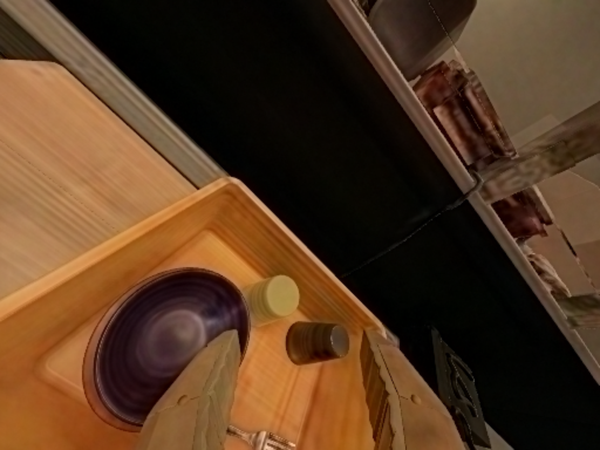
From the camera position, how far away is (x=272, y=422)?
29.1 centimetres

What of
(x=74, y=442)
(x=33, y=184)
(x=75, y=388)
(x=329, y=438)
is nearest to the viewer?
(x=74, y=442)

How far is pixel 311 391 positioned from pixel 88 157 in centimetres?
54.9

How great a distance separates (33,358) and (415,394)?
0.33 metres

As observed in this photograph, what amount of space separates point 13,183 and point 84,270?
0.724 feet

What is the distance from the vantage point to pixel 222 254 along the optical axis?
355 mm

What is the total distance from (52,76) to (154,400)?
513mm

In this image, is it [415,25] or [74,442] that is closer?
[74,442]

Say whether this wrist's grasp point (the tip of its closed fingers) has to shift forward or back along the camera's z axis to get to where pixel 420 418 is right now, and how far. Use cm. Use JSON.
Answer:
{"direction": "back", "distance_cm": 4.7}

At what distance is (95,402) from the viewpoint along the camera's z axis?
0.17 metres

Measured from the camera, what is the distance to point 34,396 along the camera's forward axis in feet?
0.53

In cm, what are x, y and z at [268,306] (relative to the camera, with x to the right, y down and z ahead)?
(-4.5, 11.9, 27.2)

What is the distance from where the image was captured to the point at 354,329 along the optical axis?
0.38 metres

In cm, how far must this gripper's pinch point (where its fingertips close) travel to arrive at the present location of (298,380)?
32.4

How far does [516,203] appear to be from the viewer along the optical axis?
0.38 metres

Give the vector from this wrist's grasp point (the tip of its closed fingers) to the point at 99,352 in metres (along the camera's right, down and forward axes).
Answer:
(-0.171, 0.043, 0.052)

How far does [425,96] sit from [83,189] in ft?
1.85

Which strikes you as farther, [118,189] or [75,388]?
[118,189]

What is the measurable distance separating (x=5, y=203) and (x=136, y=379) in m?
0.26

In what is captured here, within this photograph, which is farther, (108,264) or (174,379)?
(174,379)

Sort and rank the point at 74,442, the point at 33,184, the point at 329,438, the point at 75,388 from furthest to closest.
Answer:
the point at 329,438 > the point at 33,184 > the point at 75,388 > the point at 74,442

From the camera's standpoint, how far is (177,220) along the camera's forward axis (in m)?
0.23

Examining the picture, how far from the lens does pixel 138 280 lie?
10.29 inches

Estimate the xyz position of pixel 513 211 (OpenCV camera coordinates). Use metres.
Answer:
(0.444, -0.028, 0.387)

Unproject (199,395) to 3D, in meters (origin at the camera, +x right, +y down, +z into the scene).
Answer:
(-0.036, 0.061, 0.066)

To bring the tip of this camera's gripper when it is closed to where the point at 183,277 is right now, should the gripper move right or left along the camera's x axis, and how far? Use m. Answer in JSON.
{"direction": "left", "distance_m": 0.148}

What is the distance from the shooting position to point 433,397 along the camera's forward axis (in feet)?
0.22
